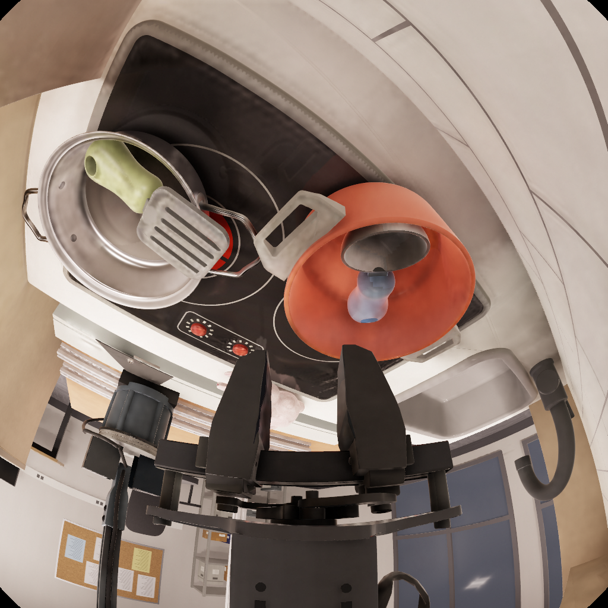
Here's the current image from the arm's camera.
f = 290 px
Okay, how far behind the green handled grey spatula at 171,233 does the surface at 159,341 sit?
0.117 m
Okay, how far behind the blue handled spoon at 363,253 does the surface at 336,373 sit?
0.119 m
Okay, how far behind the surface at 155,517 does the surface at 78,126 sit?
0.033 m
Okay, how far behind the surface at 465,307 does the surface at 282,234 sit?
0.027 m
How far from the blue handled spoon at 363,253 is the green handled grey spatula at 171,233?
0.082 m
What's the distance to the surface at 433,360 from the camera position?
0.233 m
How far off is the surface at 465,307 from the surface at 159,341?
0.228 m
